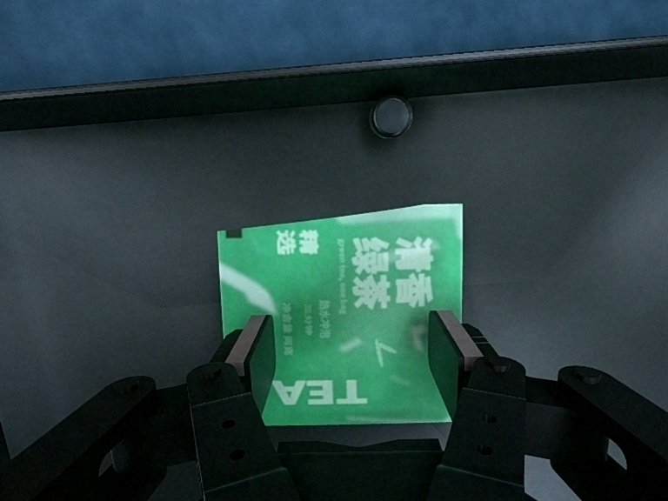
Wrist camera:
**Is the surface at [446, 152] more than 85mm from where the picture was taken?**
yes

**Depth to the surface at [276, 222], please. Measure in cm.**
15.9cm, roughly.

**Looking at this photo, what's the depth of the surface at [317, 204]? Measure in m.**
The camera is 0.157m from the surface at [317, 204].

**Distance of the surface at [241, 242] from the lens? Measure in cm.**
I'd say 16.1cm.

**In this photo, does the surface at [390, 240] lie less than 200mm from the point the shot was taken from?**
yes

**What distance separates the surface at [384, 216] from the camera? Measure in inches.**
Its depth is about 6.2in.

